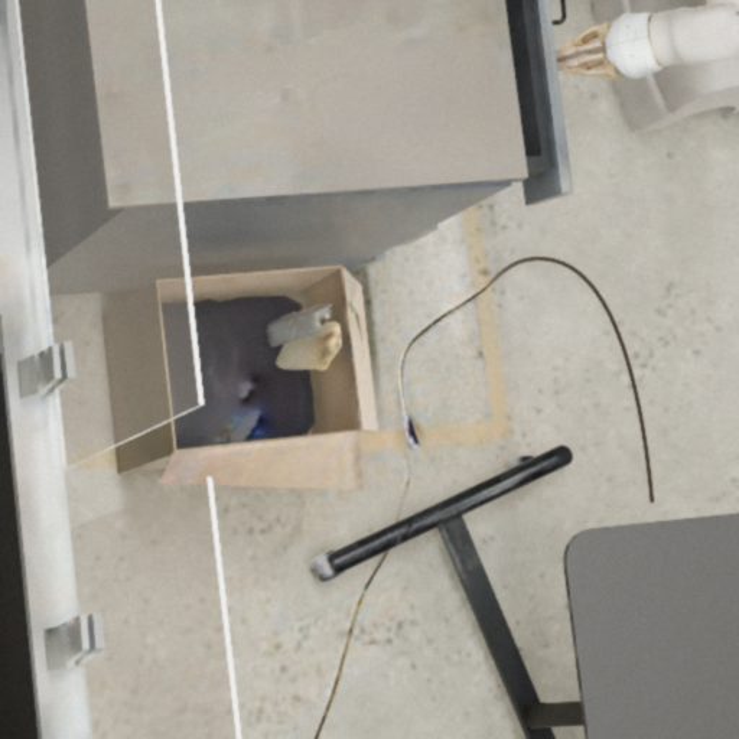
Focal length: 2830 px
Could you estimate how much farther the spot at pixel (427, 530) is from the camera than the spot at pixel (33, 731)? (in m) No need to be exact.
0.8 metres

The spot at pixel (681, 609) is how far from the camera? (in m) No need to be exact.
4.3 metres

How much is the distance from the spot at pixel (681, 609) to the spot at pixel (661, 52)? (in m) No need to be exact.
0.8 metres

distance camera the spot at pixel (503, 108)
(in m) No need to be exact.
4.1 metres

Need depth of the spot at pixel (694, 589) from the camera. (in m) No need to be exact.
4.3 metres

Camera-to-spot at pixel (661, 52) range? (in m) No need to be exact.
4.2 metres

